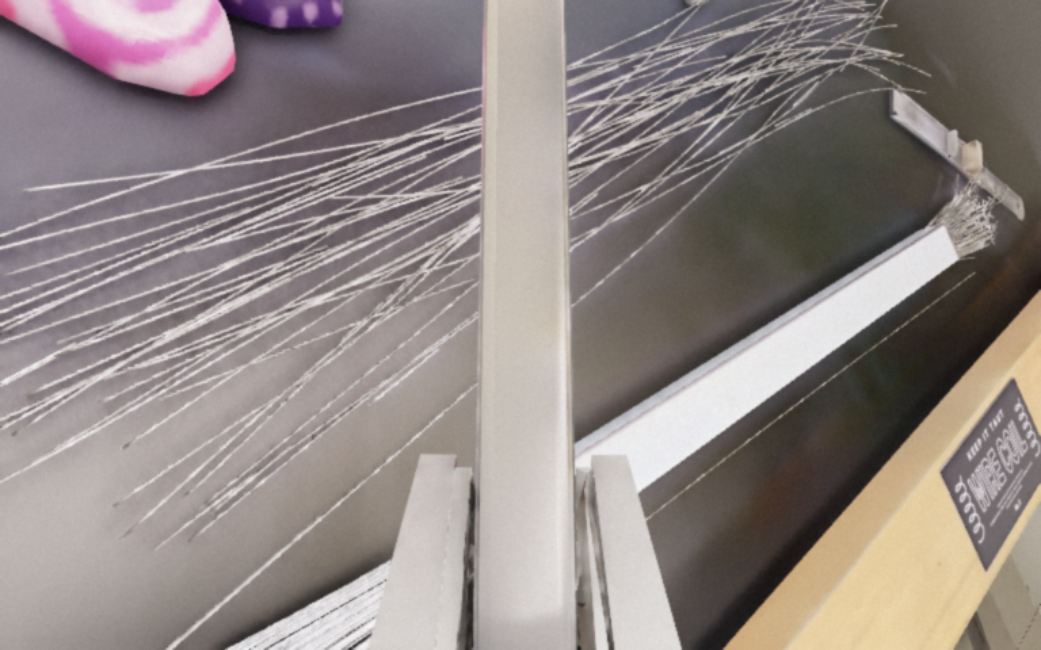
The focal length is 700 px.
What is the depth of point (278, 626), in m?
0.201
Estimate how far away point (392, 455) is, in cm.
23.2
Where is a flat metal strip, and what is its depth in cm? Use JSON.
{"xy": [921, 123], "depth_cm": 47.5}
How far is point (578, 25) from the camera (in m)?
0.323
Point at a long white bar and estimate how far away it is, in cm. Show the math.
Position in the image: (744, 363)
Edge pixels: (750, 334), (783, 387)
Apparent size = √((783 - 750)² + (387 - 334)²) = 62 px
Actual size ≈ 2.9 cm
Depth = focal length × actual size / apparent size = 700 × 2.9 / 62 = 32.7 cm
